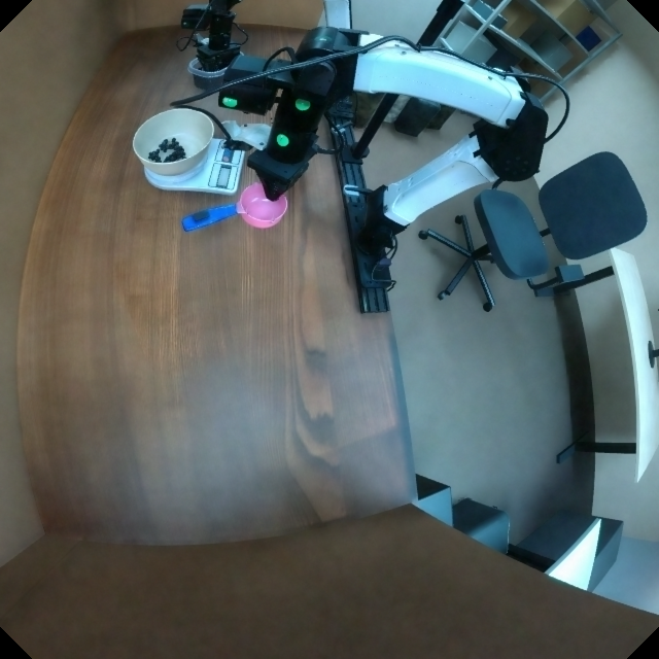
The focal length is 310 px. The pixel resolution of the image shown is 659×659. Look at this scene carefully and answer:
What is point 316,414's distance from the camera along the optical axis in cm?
55.3

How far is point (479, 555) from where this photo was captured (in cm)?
32.1

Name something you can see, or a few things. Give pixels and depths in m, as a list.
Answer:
- pink scoop [271,211]: 0.466 m

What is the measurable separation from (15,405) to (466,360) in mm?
1860

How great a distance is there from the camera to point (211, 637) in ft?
0.65

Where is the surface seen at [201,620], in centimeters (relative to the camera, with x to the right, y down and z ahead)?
(-15.7, 35.5, 22.8)

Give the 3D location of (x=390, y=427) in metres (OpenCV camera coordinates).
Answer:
(0.125, 0.200, 0.592)

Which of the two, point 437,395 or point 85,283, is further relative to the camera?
point 437,395

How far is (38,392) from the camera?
0.39 metres

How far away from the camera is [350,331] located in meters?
0.60

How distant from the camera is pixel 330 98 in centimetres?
28.4

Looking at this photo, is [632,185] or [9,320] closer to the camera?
[9,320]

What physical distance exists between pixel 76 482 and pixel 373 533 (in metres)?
0.56

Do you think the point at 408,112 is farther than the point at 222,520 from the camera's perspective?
Yes

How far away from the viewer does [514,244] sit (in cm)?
123.5

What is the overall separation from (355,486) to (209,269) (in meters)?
0.51

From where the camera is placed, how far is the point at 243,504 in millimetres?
478

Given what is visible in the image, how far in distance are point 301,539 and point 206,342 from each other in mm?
401
